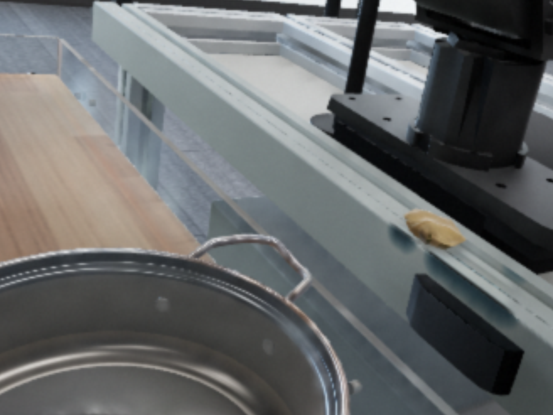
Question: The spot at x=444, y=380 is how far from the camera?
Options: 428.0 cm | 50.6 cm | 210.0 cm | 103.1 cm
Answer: 50.6 cm

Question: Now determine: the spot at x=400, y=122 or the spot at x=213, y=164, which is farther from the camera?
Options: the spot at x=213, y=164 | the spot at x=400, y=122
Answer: the spot at x=213, y=164

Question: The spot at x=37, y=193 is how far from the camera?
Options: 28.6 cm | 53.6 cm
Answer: 28.6 cm

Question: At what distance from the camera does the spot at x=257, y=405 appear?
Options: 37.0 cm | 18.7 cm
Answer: 18.7 cm

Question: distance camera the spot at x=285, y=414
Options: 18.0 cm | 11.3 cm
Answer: 18.0 cm

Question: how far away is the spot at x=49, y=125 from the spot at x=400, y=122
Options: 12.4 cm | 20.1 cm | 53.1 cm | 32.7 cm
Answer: 20.1 cm

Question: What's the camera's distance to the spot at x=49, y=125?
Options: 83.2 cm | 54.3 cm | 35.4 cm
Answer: 35.4 cm

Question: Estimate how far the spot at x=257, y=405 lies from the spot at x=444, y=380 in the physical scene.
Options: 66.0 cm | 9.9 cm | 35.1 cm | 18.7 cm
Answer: 35.1 cm

